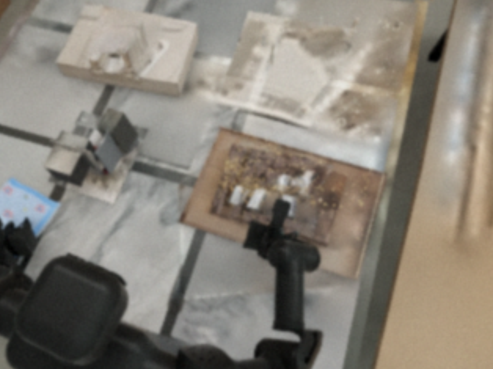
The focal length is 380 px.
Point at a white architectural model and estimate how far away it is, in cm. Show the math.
Position in the image: (105, 60)
Endpoints: (67, 37), (191, 60)
Span in the image = √((191 - 67)² + (60 - 37)²) = 126 px
Actual span ≈ 56.1 cm
Distance = focal length · actual span / span in the image = 380 · 56.1 / 126 = 169.2 cm
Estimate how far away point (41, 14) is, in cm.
186.1
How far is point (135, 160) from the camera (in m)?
1.53
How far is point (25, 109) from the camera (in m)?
1.67
